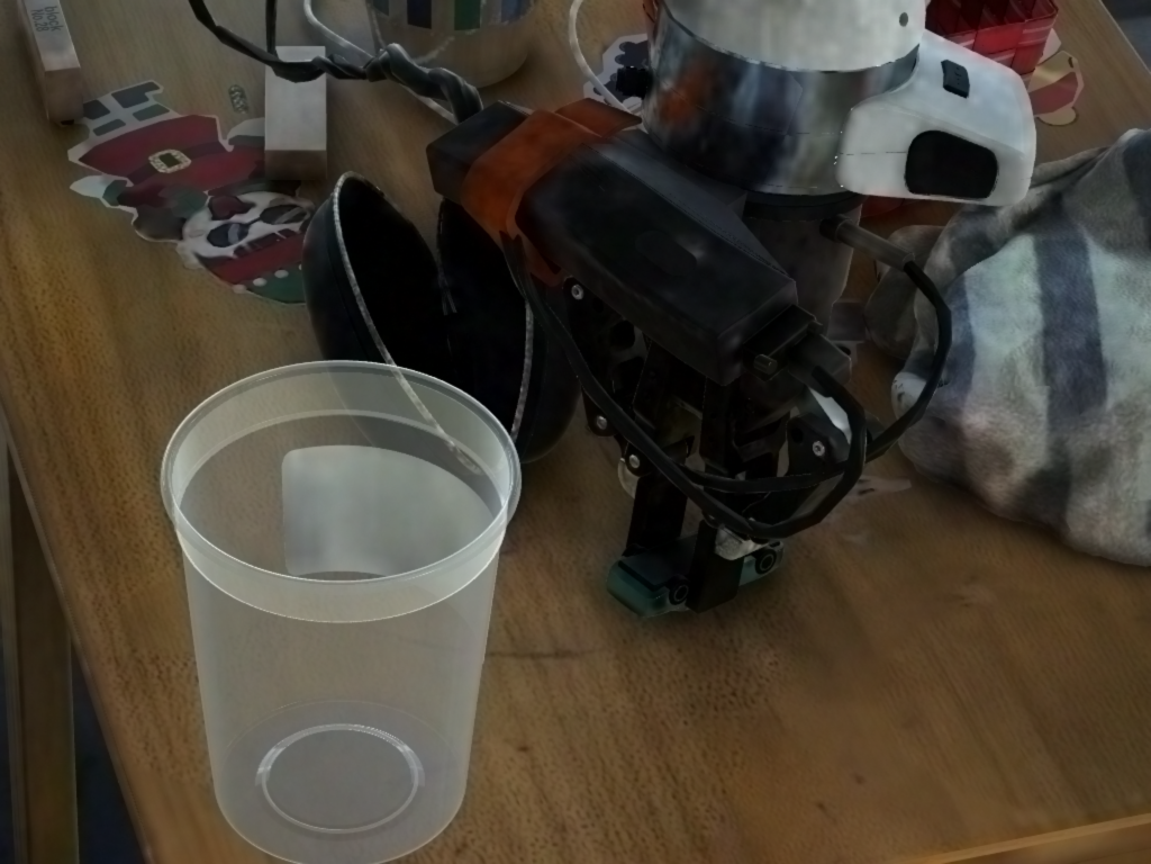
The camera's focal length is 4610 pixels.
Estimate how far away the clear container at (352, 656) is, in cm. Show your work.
True span ≈ 9.7 cm
Opposite edges: (190, 612), (491, 612)
Span in the image = 491 - 190 = 301 px
Depth = focal length × true span / span in the image = 4610 × 9.7 / 301 = 148.6 cm
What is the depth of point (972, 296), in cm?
169.3
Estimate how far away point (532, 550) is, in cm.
166.9
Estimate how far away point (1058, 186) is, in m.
1.763
